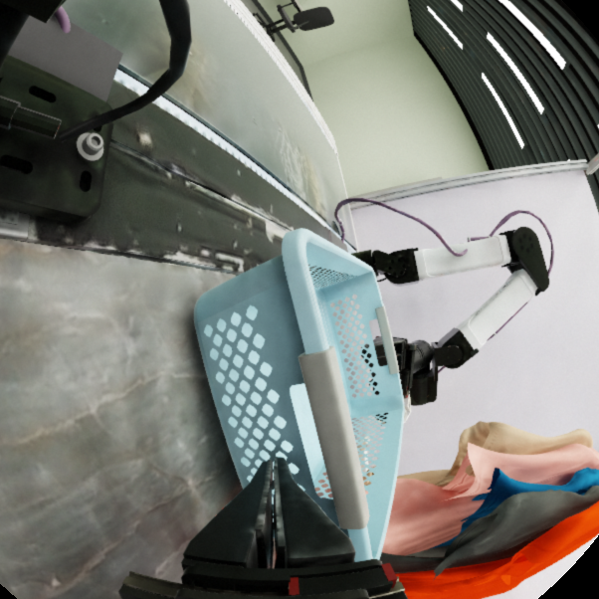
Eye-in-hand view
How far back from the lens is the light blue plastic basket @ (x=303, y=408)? 27.6 centimeters or so.
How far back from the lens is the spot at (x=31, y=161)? 6.3 centimeters or so.
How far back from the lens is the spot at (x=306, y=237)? 13.0 centimeters or so.
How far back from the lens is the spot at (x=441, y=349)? 46.6 centimeters or so.
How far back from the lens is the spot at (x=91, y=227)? 10.3 centimeters or so.
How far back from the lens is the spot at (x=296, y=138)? 43.9 centimeters or so.
